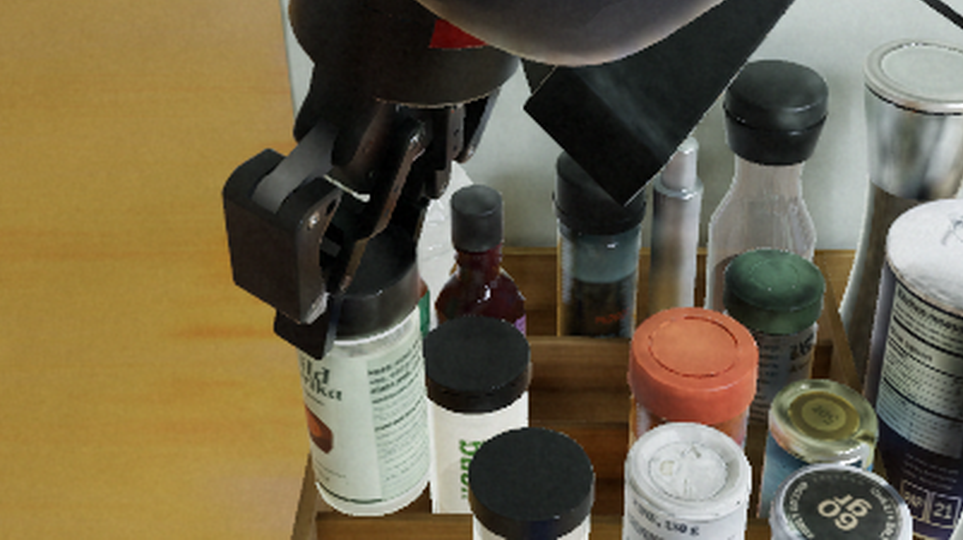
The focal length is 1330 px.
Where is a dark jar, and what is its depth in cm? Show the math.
Pixel: (613, 274)
Edge pixels: (557, 279), (635, 281)
Span in the image = sqrt((635 - 557)**2 + (281 - 279)**2) = 78 px
Real span ~ 4.1 cm
Distance from the camera = focal length * real span / span in the image = 1330 * 4.1 / 78 = 69.9 cm
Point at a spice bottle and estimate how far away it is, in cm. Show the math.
Pixel: (373, 447)
Edge pixels: (307, 424), (427, 407)
Span in the image = sqrt((427 - 307)**2 + (424 - 407)**2) = 121 px
Real span ~ 4.5 cm
Distance from the camera = focal length * real span / span in the image = 1330 * 4.5 / 121 = 49.5 cm
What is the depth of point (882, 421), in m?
0.620
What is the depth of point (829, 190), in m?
0.744
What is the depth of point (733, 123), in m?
0.649
